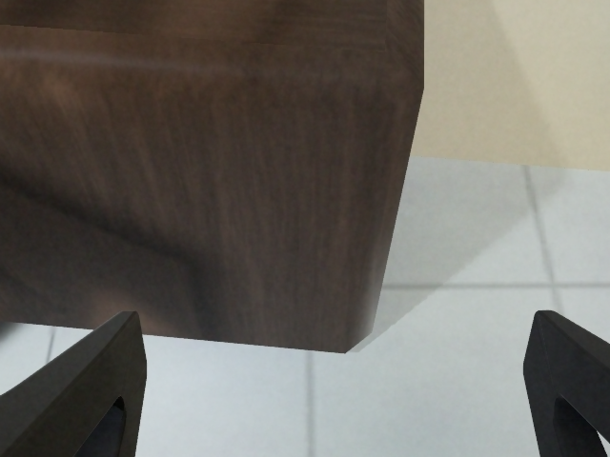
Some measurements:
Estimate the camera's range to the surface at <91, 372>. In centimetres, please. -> 9.1
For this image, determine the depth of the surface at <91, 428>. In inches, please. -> 3.6
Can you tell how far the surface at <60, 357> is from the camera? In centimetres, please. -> 9.3
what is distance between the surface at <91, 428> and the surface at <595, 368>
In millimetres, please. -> 68
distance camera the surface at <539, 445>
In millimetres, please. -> 112
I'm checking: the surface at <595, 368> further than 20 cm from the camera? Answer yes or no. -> No
